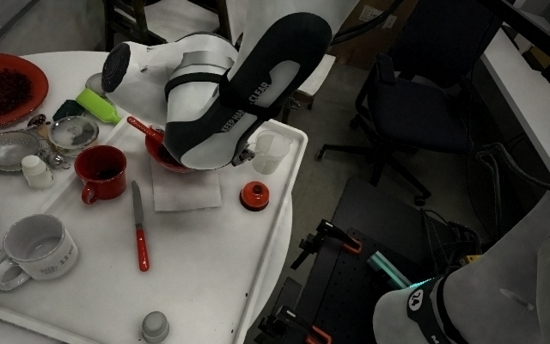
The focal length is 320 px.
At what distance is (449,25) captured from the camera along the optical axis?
1532 millimetres

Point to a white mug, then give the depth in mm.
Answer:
(37, 240), 572 mm

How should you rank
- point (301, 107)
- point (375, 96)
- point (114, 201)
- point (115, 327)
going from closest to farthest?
point (115, 327)
point (114, 201)
point (375, 96)
point (301, 107)

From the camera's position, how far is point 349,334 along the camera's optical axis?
1.846ft

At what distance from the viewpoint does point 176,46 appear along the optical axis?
0.399m

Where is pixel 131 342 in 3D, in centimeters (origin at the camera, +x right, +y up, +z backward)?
(-24.2, -28.6, -53.5)

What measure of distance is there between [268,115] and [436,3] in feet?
5.002

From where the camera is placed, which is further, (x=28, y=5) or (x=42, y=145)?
(x=28, y=5)

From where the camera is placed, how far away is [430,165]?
2131 mm

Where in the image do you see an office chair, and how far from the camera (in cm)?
(447, 41), 158.0 cm

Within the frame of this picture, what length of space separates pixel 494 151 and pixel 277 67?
1.026 feet

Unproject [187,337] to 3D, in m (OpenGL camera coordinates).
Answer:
(-0.153, -0.291, -0.560)

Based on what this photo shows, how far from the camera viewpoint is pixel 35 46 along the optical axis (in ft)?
4.333

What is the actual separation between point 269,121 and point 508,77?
4.280 feet

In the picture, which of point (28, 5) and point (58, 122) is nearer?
point (58, 122)

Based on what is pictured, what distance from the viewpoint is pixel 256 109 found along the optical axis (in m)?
0.314

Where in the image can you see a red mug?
[84,167]

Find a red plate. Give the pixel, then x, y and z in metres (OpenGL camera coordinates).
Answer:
(38, 98), at (-0.564, 0.175, -0.759)

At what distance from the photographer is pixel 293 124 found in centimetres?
203.3

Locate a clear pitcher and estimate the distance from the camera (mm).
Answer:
(265, 158), 716 mm

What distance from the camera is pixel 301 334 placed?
1.817ft

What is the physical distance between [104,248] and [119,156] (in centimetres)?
18.4
